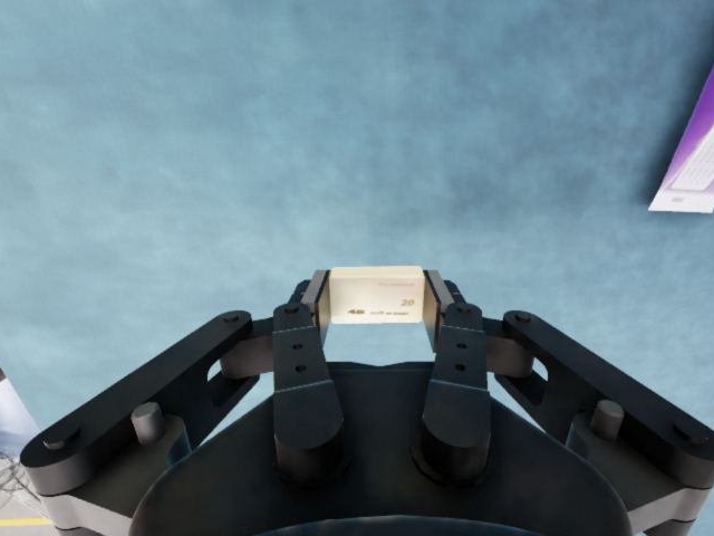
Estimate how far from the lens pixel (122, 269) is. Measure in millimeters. 250
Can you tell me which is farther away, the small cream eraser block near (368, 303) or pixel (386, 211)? pixel (386, 211)
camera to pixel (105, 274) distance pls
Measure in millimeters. 252
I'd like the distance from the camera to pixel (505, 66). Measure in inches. 7.4
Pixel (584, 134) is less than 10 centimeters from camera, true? no
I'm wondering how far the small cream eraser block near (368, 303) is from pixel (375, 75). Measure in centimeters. 13.8
